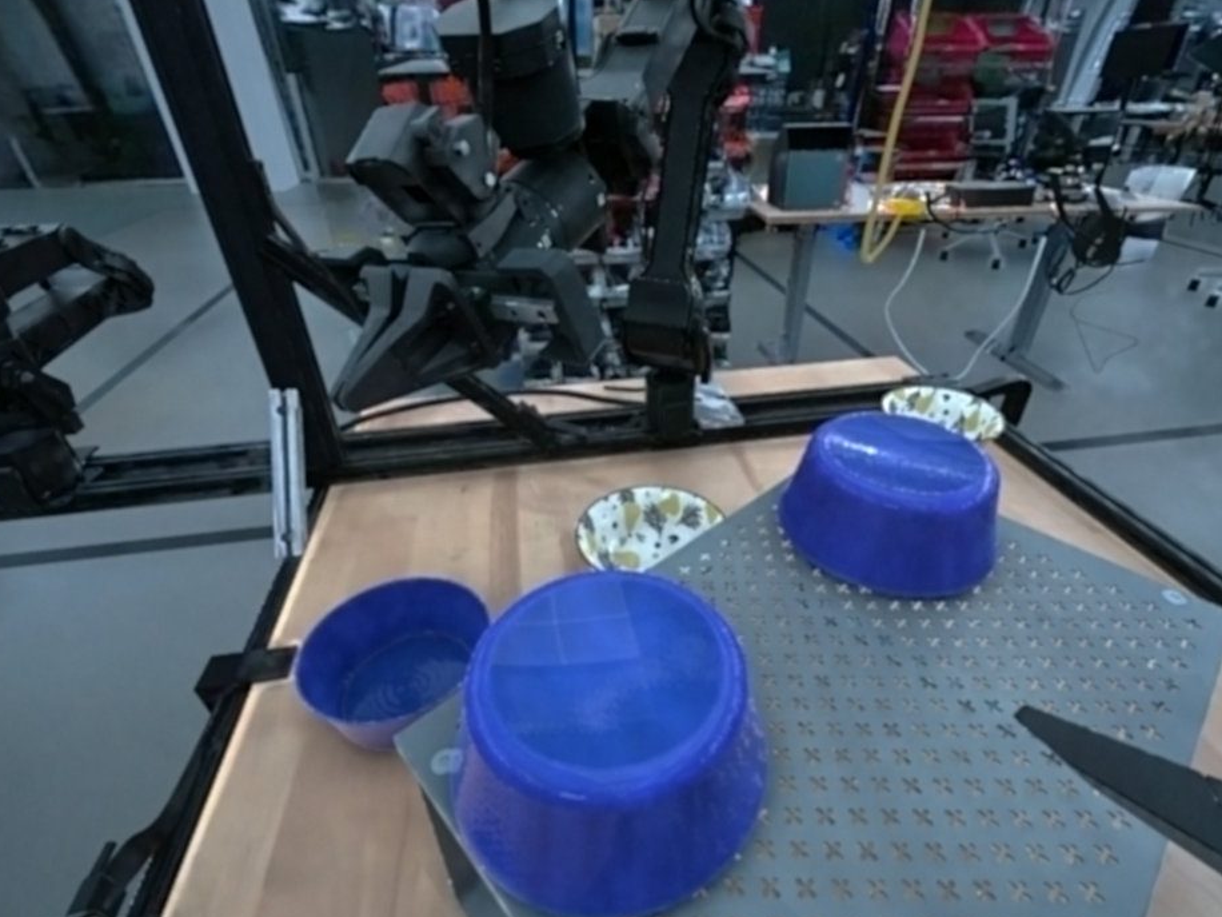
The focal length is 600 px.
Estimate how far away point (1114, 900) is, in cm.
18.9
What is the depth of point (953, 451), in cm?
31.8
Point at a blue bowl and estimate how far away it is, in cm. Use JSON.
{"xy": [563, 736], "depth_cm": 18.1}
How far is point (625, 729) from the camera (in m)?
0.18
